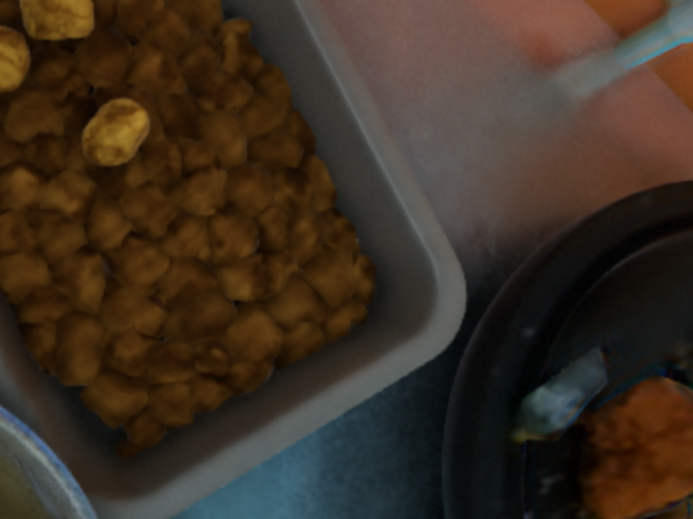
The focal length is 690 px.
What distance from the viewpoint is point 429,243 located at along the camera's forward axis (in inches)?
12.69

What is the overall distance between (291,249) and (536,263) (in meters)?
0.110

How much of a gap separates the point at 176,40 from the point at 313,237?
4.31 inches

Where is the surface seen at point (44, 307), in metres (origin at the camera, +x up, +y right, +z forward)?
(-0.020, -0.125, 0.270)

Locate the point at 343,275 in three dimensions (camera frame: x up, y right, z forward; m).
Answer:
(-0.008, -0.003, 0.330)

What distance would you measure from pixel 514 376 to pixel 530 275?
47 millimetres

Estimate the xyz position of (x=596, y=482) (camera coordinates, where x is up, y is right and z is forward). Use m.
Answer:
(-0.102, 0.110, 0.345)

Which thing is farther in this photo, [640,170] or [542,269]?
[640,170]

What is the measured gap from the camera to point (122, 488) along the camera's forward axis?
0.259m

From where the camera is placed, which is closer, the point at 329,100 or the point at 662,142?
the point at 329,100

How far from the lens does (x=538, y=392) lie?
0.312 meters

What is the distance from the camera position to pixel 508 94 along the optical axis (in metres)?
0.413

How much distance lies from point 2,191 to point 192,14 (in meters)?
0.120

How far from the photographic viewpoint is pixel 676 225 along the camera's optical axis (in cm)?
36.0

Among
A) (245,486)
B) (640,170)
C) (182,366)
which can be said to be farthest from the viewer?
(640,170)

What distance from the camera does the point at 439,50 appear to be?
1.303ft

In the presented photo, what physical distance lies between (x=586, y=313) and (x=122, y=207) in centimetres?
22.3

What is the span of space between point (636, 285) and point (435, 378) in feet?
0.339

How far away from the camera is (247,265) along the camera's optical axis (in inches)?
12.21

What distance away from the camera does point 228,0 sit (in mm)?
335

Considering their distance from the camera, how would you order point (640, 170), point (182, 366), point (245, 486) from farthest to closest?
point (640, 170), point (245, 486), point (182, 366)

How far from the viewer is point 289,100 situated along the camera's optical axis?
1.094 feet
